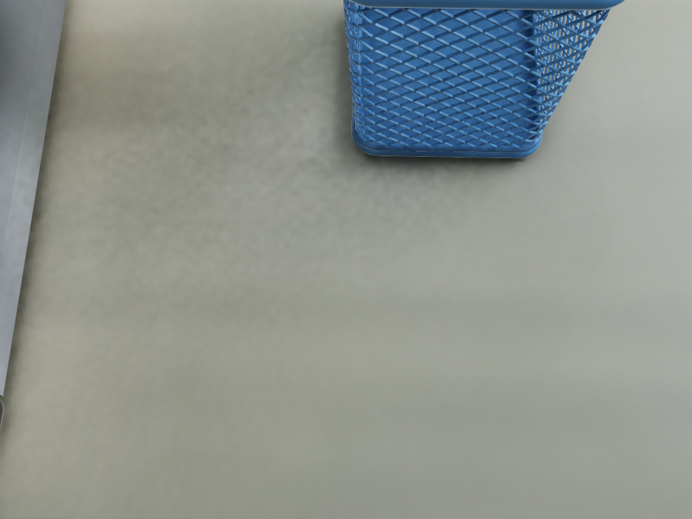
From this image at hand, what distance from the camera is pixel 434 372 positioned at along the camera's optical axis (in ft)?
0.89

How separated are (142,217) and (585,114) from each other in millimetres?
165

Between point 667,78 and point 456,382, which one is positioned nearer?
point 456,382

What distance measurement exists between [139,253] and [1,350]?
0.06 meters

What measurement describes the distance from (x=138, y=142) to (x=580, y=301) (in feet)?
0.55

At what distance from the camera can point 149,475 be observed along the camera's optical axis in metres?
0.26

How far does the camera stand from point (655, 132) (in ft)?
0.98

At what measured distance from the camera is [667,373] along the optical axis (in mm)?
269

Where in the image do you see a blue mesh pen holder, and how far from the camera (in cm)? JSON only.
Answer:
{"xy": [427, 107], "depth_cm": 26.1}

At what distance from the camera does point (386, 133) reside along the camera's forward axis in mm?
295

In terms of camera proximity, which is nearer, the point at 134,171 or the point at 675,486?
the point at 675,486

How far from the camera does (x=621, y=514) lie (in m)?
0.26

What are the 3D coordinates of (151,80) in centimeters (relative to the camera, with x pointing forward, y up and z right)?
(30.8, 6.7, -7.3)

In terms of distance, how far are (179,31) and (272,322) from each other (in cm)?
12.2

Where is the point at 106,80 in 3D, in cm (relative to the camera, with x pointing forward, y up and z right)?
(30.9, 6.8, -9.0)

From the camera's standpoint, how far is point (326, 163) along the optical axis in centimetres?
29.6

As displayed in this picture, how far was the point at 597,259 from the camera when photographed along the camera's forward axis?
282 millimetres
